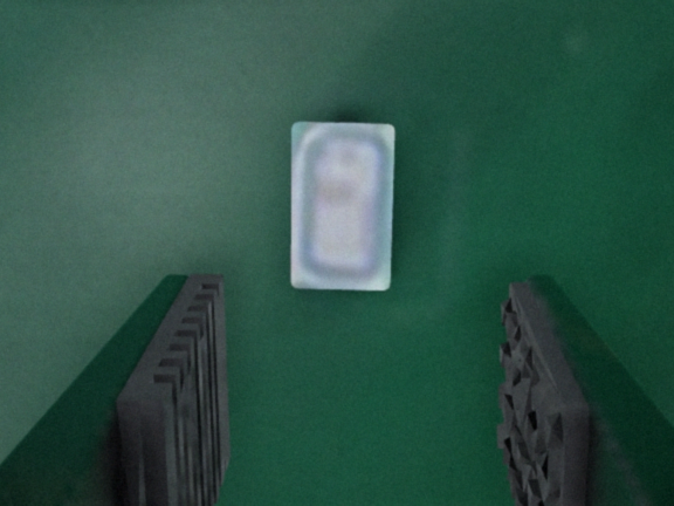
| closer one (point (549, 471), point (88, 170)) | Point (549, 471) |
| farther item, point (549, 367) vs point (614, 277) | Point (614, 277) |
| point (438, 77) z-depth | 15 cm |
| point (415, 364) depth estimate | 16 cm |
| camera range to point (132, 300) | 16 cm |
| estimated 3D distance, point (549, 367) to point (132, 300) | 8 cm |
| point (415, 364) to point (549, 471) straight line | 6 cm |
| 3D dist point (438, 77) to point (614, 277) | 4 cm |
